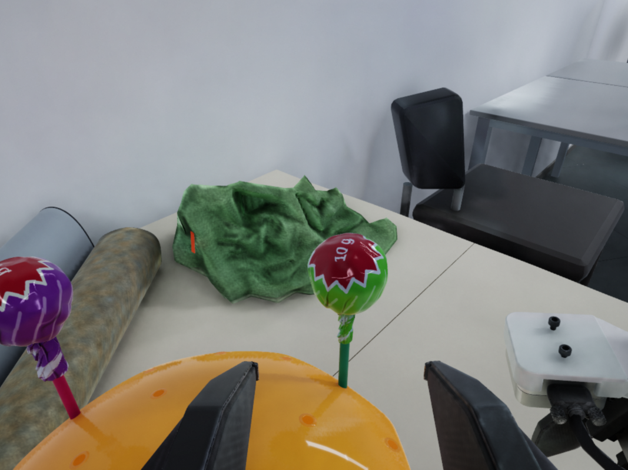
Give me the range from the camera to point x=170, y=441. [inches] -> roughly 3.1 inches
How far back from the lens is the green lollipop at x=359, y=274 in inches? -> roughly 5.3 inches
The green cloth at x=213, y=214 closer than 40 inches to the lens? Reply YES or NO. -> YES
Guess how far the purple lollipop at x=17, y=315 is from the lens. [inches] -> roughly 4.9 inches
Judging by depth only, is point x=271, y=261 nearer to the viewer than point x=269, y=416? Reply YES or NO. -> NO
